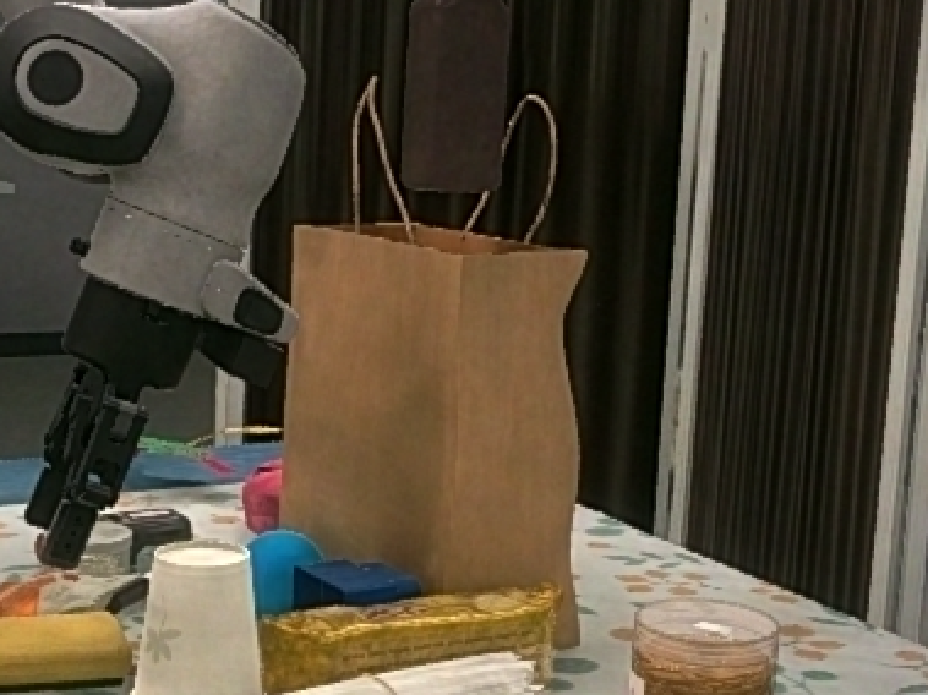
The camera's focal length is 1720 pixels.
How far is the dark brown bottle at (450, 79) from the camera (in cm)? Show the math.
Real span ≈ 6.7 cm
Endpoints: (406, 77), (506, 83)
Apparent span = sqrt((506 - 406)^2 + (83 - 77)^2) = 100 px
Depth = focal length * real span / apparent span = 1720 * 6.7 / 100 = 115.2 cm
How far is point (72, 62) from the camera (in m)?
0.980
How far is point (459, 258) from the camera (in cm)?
105.4
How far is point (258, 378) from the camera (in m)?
1.021
